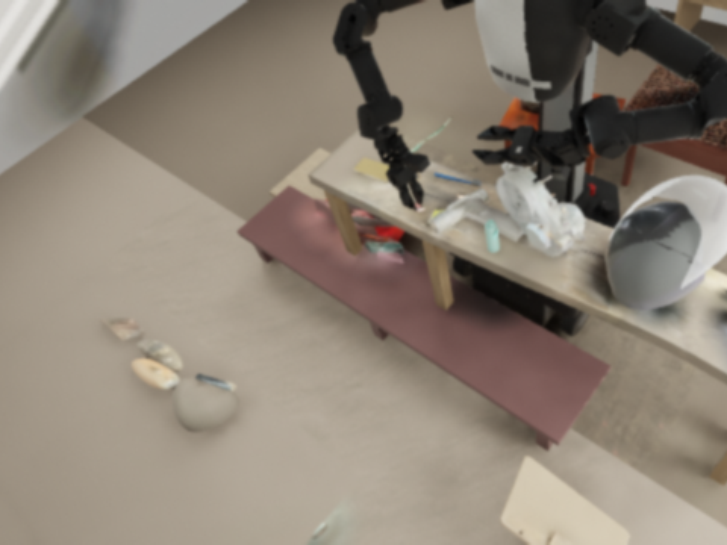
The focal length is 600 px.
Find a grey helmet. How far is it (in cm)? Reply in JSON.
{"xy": [670, 242], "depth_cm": 145.2}
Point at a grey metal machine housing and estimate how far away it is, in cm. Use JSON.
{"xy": [556, 235], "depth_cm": 166.5}
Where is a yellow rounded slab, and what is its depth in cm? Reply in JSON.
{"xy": [379, 170], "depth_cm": 210.0}
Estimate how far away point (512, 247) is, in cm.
182.4
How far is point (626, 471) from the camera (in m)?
2.033
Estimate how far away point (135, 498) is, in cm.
225.1
